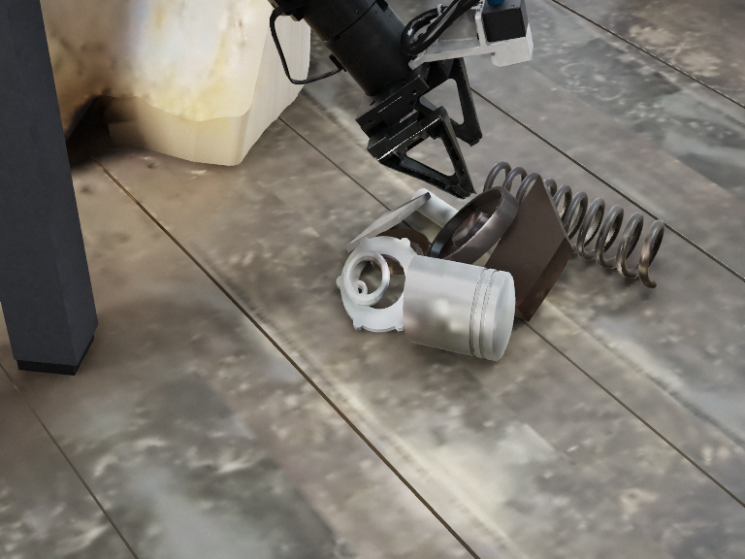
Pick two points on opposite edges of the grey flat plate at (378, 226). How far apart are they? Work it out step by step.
Actual size ≈ 8.8 cm
Edge pixels: (347, 245), (430, 195)
Apparent size = √((430 − 347)² + (245 − 195)²) = 97 px
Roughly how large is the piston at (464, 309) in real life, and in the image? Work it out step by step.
Actual size ≈ 8.6 cm
Edge pixels: (403, 297), (514, 319)
Apparent size = √((514 − 403)² + (319 − 297)²) = 113 px
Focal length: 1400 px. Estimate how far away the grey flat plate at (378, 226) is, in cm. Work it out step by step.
Depth = focal length × actual size / apparent size = 1400 × 8.8 / 97 = 127.0 cm
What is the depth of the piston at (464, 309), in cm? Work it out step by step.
Depth = focal length × actual size / apparent size = 1400 × 8.6 / 113 = 106.5 cm
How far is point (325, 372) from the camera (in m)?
1.071
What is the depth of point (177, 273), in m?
1.177
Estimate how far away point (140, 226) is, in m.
1.234
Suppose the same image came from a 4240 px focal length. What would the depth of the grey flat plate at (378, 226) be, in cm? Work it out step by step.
Depth = focal length × actual size / apparent size = 4240 × 8.8 / 97 = 384.7 cm
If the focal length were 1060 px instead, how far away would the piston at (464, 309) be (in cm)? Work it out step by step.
Depth = focal length × actual size / apparent size = 1060 × 8.6 / 113 = 80.7 cm
